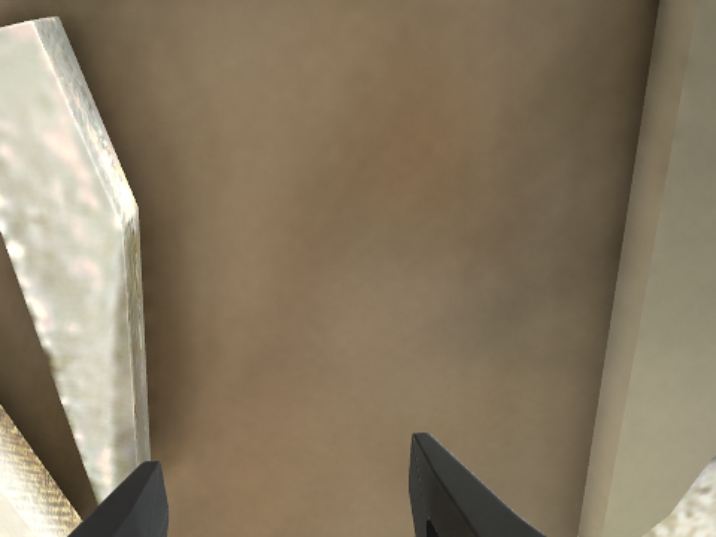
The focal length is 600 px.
[INFO] the wooden offcut @ (36, 139) observed depth: 11.3 cm.
[INFO] front-most of the point at (522, 143), the point at (552, 525): The point at (522, 143).
[INFO] 3D dist the point at (664, 281) to the wooden offcut @ (36, 139): 13.8 cm.
